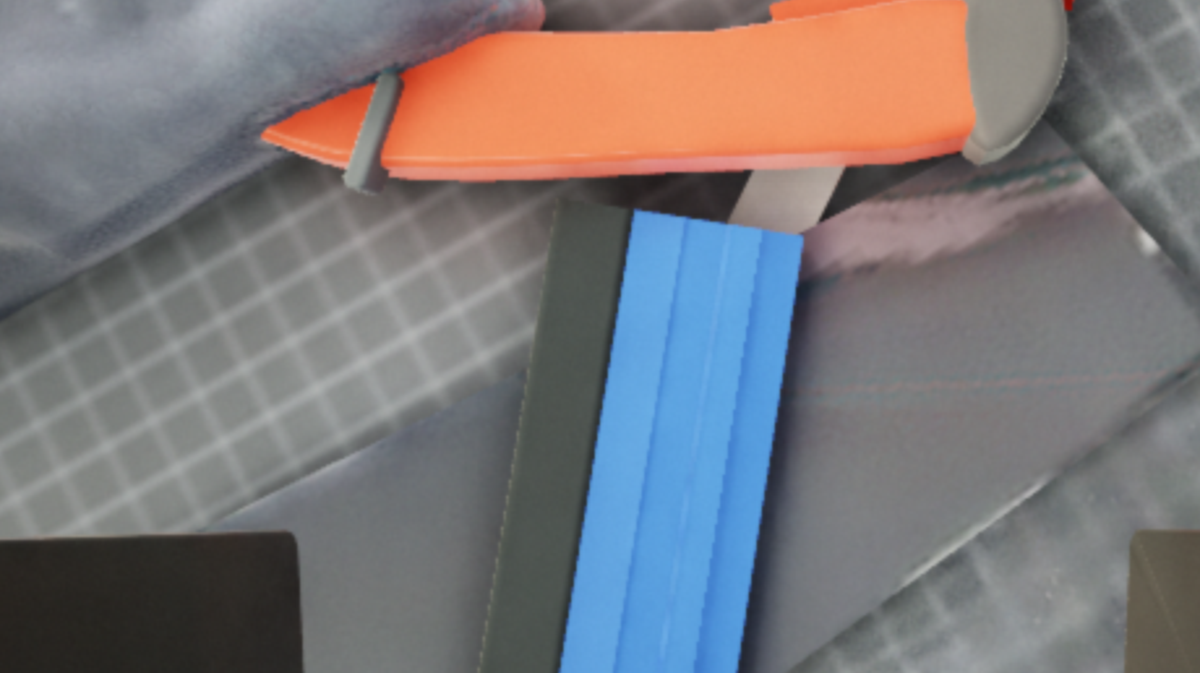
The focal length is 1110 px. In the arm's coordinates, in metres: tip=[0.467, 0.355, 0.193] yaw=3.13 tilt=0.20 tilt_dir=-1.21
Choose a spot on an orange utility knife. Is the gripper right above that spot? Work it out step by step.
Orange utility knife: at (781, 95)
Going straight down, the gripper lands at: (763, 452)
Gap right in the image ≈ 0.004 m
Gap up in the image ≈ 0.057 m
Image right, in the arm's axes = (cos(yaw), sin(yaw)) = (cos(3.13), sin(3.13)) = (-1.000, 0.012)
Image up, in the arm's axes = (-sin(yaw), cos(yaw)) = (-0.012, -1.000)
Move = gap right × image right + gap up × image up = 0.004 × (-1.000, 0.012) + 0.057 × (-0.012, -1.000) = (-0.005, -0.057) m
Target = tip + move = (0.467, 0.355) + (-0.005, -0.057) = (0.462, 0.298) m
Distance to move = √((-0.005)² + (-0.057)²) = 0.057 m
Lined up (within 0.02 m)? 0.057 ≥ 0.02, so no
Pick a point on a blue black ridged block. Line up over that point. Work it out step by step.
Blue black ridged block: at (676, 452)
Going straight down, the gripper lands at: (763, 452)
Gap right in the image ≈ -0.014 m
Gap up in the image ≈ 0.000 m
Image right, in the arm's axes = (cos(yaw), sin(yaw)) = (cos(3.13), sin(3.13)) = (-1.000, 0.012)
Image up, in the arm's axes = (-sin(yaw), cos(yaw)) = (-0.012, -1.000)
Move = gap right × image right + gap up × image up = -0.014 × (-1.000, 0.012) + 0.000 × (-0.012, -1.000) = (0.014, 0.000) m
Target = tip + move = (0.467, 0.355) + (0.014, 0.000) = (0.481, 0.355) m
Distance to move = √(0.014² + 0.000²) = 0.014 m
Lined up to begin with (within 0.02 m)? 0.014 < 0.02, so yes
